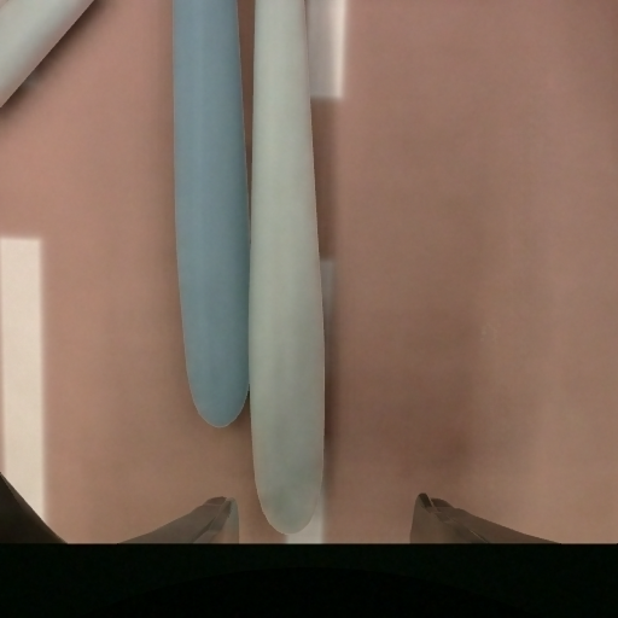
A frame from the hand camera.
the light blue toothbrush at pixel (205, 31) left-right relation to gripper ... left
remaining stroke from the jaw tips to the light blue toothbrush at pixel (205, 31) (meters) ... 0.037
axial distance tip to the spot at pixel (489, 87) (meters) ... 0.048
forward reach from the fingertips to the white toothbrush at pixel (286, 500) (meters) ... 0.007
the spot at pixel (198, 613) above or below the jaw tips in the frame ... below
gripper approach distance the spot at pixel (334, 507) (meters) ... 0.013
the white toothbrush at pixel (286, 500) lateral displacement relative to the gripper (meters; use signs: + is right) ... -0.008
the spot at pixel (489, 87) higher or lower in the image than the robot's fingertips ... higher
